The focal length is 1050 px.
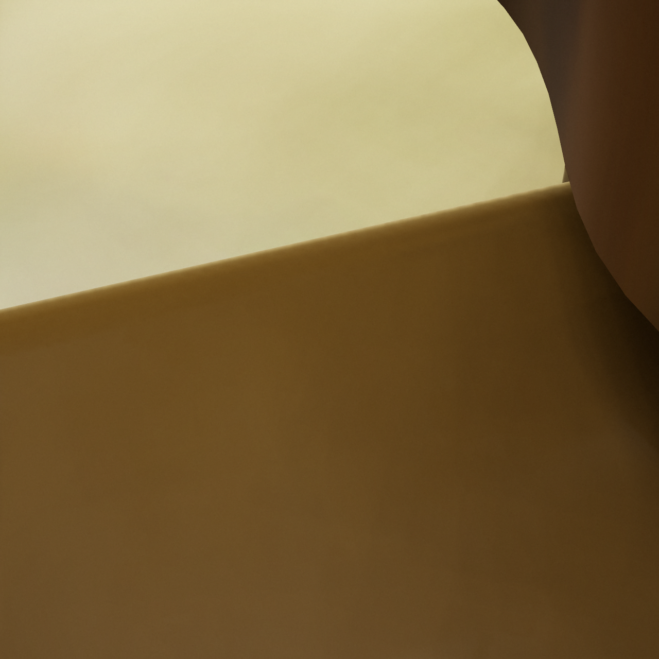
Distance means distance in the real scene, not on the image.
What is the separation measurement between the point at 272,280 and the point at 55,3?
1021 millimetres

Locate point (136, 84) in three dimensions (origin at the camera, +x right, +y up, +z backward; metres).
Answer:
(-0.198, 0.252, -1.078)

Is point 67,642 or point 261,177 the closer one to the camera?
point 67,642

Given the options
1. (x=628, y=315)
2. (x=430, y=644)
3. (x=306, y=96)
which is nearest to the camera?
(x=430, y=644)

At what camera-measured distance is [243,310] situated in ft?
0.805

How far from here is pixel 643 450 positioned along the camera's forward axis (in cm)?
22.0

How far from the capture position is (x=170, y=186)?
0.987 m

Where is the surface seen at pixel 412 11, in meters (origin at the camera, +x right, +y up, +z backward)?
(0.091, 0.347, -1.146)

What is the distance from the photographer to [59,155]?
101.5 cm

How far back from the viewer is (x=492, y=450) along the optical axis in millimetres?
221

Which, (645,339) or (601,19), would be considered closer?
(601,19)

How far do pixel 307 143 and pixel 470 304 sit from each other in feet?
2.609

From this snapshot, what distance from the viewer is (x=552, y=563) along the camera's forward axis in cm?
20.5

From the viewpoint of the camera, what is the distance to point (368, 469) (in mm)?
219

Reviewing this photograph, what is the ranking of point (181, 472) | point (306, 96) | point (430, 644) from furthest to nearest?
point (306, 96) > point (181, 472) > point (430, 644)

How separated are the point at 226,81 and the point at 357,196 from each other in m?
0.213

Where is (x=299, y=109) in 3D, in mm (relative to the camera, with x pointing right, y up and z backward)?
(-30, 220, -1050)

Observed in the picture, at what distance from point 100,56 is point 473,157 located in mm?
411

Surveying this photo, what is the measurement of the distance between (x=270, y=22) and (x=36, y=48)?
0.821ft

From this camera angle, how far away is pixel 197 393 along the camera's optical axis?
231 mm

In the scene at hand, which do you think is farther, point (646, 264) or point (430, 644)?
point (430, 644)

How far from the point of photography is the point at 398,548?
208 millimetres

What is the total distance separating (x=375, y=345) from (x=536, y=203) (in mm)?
62
